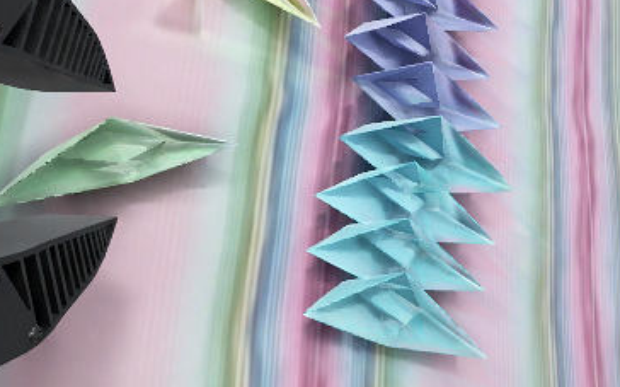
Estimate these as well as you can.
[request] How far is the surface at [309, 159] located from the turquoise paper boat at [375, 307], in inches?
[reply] 3 in
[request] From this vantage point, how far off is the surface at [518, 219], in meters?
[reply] Approximately 0.31 m.
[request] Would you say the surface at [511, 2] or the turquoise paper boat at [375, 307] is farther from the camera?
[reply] The surface at [511, 2] is the more distant one.
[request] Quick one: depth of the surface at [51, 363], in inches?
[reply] Close to 8 in.
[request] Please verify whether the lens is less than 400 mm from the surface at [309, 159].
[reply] yes
